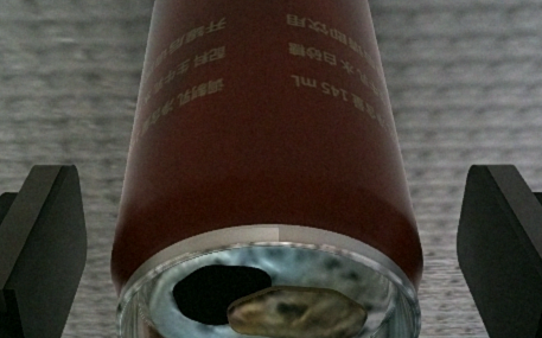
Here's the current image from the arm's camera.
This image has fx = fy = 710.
1. Of pixel (75, 224) and pixel (212, 157), which is a longer way from the camera?
A) pixel (75, 224) B) pixel (212, 157)
A
2. Is pixel (182, 267) located more distant from the camera compared to pixel (358, 14)?
A) No B) Yes
A
3. Estimate how far from the lens pixel (173, 335) is.
A) 0.245 meters B) 0.060 meters C) 0.121 meters
C
